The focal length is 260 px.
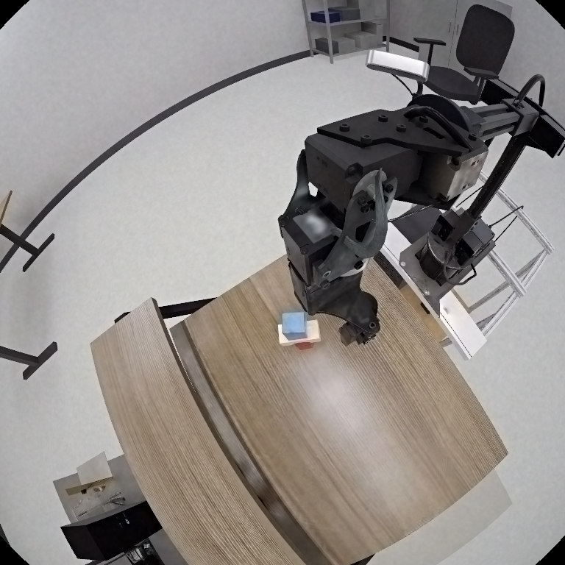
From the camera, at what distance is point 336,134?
0.10m

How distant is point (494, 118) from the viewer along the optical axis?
0.384 ft

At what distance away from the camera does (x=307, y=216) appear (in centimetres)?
13.7

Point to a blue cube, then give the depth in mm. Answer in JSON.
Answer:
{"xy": [296, 323], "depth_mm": 335}

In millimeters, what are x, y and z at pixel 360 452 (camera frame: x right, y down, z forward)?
(138, 298, 379)

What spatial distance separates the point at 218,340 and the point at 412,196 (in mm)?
463

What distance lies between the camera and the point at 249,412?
44.2 centimetres

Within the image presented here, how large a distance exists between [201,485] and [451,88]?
7.016ft

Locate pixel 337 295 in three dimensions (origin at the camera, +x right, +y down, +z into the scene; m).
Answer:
(0.040, 0.009, 0.190)

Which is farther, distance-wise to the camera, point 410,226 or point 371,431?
point 410,226

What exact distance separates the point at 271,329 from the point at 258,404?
146mm

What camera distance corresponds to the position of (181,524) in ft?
0.85

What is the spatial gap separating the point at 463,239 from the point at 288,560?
1.860 feet

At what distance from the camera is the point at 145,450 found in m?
0.32

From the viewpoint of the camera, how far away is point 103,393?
364 millimetres

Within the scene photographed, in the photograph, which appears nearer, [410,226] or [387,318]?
[387,318]

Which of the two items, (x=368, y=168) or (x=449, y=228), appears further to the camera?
(x=449, y=228)

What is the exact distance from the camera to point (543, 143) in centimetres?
13.6
